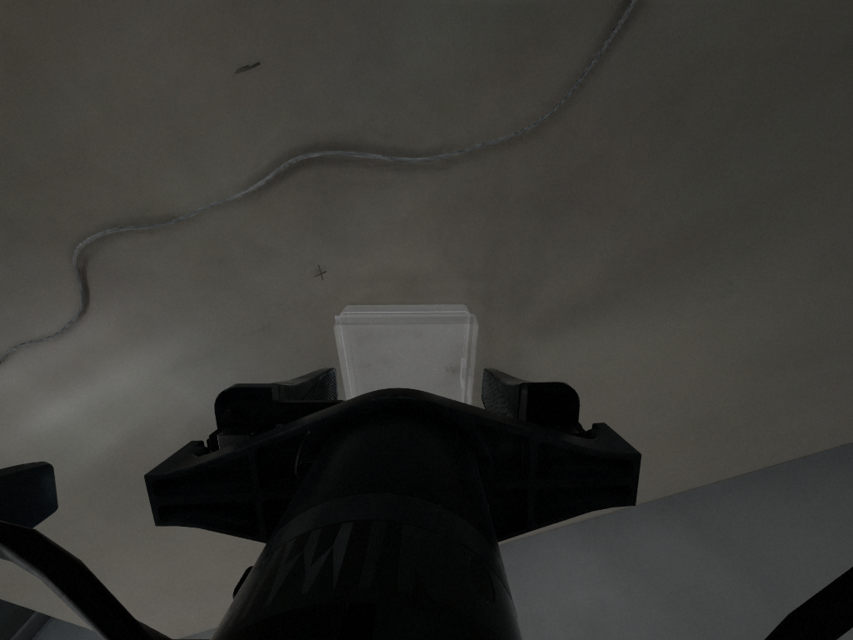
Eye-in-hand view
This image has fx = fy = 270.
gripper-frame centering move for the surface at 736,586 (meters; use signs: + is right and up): 0.27, -0.19
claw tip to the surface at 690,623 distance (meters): 0.31
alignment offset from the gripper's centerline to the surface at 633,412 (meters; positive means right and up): 0.19, -0.05
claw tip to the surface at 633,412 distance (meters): 0.20
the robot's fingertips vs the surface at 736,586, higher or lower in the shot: higher
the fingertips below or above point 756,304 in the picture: below
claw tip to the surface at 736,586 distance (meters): 0.33
